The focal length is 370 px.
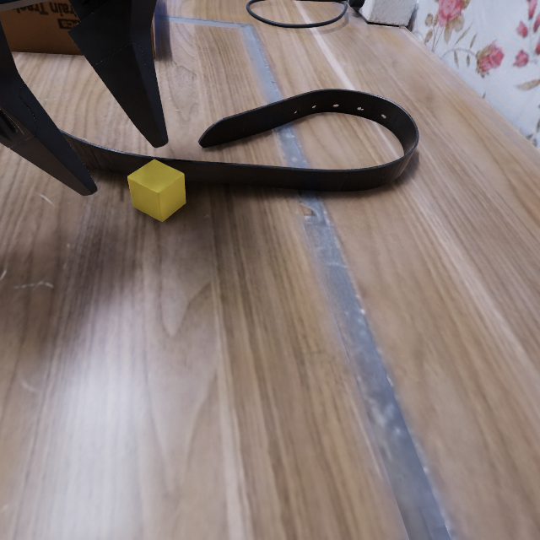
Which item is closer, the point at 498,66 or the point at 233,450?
the point at 233,450

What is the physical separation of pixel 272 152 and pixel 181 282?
156 mm

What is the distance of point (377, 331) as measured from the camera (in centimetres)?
21.0

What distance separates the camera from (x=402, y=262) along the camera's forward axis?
248 mm

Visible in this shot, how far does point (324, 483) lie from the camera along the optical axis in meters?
0.156

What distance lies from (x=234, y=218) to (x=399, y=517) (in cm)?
19.0

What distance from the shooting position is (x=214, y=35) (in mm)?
468

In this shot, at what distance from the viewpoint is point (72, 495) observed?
14.2 centimetres

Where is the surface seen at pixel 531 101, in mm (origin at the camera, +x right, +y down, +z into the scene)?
(279, -179, 389)

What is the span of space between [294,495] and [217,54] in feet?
1.478

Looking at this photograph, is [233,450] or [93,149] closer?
[233,450]

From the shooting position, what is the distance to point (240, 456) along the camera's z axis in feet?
0.520

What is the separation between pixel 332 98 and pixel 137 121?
22.3 centimetres

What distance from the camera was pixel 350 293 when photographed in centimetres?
22.5

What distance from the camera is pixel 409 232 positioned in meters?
0.269

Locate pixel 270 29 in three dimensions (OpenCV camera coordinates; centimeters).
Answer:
(0.1, -33.5, 50.9)

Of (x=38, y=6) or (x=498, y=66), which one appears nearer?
(x=38, y=6)
